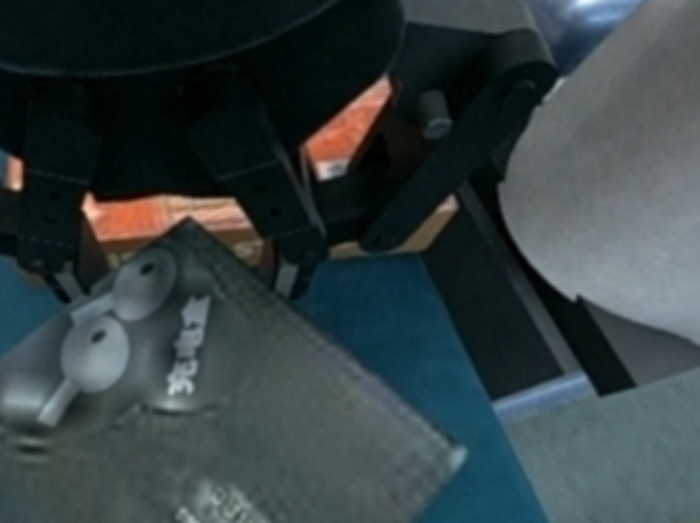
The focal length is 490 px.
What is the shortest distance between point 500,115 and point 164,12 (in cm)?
7.1

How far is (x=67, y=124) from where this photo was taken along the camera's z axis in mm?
67

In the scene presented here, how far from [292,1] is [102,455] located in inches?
4.48

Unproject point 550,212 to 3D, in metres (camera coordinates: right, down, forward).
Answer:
(0.086, -0.021, 0.288)

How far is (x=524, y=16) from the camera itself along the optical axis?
9.6 centimetres

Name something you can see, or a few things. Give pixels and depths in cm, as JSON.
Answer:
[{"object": "dark grey box", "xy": [277, 444], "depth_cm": 12.5}]

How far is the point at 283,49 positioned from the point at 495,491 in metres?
0.240

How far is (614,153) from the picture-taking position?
0.852ft

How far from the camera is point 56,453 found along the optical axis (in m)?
0.107

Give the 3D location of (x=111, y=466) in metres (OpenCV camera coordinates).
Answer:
(-0.063, 0.053, 0.110)

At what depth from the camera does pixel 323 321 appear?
27.2 cm

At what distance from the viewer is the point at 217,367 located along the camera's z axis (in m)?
0.131

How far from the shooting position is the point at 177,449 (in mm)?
117

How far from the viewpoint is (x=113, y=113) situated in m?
0.077

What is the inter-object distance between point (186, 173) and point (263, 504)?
8.2 cm
